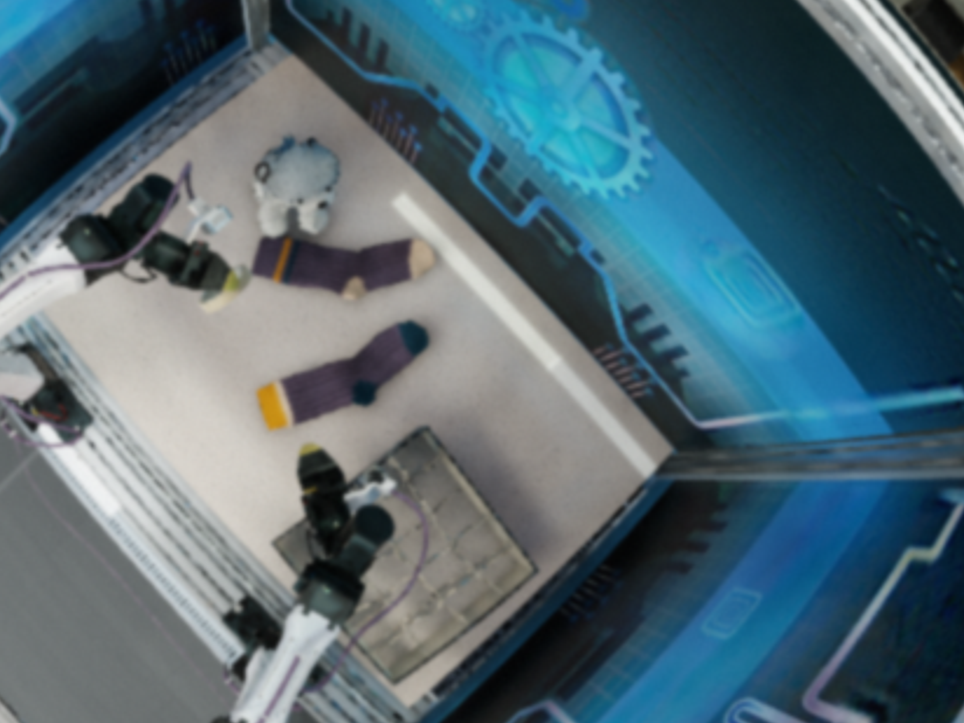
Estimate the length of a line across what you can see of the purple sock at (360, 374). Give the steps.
True size: about 31.9 cm
Endpoints: (264, 419), (428, 343)
Size in pixels = sqrt((428 - 264)^2 + (419 - 343)^2) = 181 px
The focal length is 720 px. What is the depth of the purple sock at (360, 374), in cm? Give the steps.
Distance = focal length * true size / size in pixels = 720 * 31.9 / 181 = 126.9 cm
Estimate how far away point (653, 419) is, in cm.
131.3
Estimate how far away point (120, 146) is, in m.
1.366
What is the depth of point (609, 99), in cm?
77.6
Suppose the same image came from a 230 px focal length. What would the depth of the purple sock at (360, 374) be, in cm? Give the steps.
Distance = focal length * true size / size in pixels = 230 * 31.9 / 181 = 40.5 cm
